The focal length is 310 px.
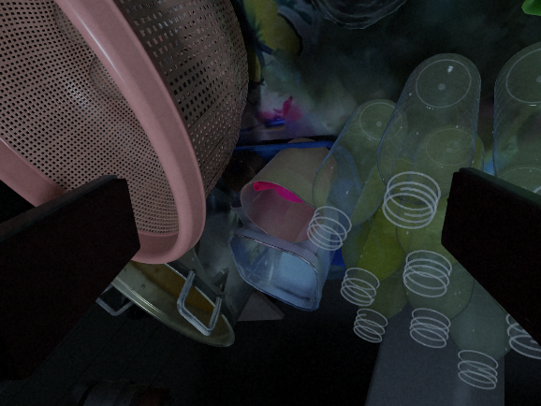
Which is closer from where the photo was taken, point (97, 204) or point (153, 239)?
point (97, 204)

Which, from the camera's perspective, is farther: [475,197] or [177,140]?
[177,140]

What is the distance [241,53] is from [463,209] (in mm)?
303

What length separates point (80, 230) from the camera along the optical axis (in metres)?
0.064

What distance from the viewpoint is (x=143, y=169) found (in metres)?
0.482

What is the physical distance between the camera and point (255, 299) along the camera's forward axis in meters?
0.869

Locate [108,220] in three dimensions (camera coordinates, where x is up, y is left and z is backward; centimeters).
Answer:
(-0.4, 3.8, -7.4)

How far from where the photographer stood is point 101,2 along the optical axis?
6.07 inches

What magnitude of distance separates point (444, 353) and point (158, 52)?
500 mm

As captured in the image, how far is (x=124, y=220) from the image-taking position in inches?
3.18

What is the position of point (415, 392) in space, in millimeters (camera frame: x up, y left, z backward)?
(-259, -198, -417)

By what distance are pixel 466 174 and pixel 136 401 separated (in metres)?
0.581

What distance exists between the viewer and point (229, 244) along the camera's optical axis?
0.440 meters

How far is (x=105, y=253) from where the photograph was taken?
7.2 centimetres

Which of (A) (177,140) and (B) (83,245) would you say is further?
(A) (177,140)

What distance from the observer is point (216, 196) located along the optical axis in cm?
54.4

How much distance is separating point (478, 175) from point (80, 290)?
92mm

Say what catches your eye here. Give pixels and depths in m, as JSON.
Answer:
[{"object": "clear square container", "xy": [256, 253], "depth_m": 0.515}, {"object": "pink colander", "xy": [181, 156], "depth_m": 0.203}, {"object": "clear bottle", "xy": [438, 136], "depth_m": 0.184}]
